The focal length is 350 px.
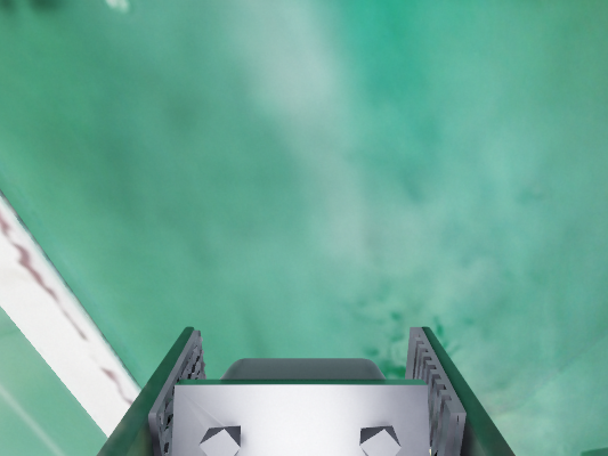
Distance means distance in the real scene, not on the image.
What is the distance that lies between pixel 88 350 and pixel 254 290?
10.5cm

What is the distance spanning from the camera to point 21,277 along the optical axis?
18.8cm

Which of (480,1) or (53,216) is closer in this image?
(480,1)

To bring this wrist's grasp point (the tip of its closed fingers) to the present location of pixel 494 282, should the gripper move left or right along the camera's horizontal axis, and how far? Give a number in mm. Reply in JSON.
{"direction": "right", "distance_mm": 103}

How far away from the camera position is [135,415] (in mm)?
89

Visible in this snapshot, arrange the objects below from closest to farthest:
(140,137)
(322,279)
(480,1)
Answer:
(480,1) → (140,137) → (322,279)

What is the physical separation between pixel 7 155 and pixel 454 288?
0.760ft

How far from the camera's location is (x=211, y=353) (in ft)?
0.69

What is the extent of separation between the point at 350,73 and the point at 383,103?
0.064 ft

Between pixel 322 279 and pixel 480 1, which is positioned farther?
pixel 322 279

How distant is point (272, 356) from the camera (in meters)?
0.21

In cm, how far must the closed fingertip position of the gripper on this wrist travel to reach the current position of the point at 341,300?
6.9

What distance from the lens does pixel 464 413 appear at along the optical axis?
8.8 cm

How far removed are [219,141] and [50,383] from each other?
196mm

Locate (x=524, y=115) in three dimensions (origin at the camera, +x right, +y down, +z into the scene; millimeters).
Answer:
(100, -51, 158)

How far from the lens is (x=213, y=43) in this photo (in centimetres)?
14.8

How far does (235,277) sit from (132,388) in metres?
0.10

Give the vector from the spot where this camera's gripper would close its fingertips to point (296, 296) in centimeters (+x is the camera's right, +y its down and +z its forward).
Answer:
(-0.6, -0.9, 6.5)

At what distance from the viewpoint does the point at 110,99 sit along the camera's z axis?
0.513 feet

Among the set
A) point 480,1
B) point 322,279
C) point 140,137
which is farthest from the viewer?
point 322,279

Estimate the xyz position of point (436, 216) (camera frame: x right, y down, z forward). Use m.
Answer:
(0.067, -0.006, 0.176)

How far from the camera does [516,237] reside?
0.593 ft

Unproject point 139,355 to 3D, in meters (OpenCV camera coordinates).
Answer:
(-0.097, 0.075, 0.210)

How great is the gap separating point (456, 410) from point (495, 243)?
0.385 ft

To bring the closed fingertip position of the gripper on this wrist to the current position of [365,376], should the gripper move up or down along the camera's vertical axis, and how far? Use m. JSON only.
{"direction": "up", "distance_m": 0.028}

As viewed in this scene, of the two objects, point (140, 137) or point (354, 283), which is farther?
point (354, 283)

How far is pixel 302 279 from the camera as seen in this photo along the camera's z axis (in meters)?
0.19
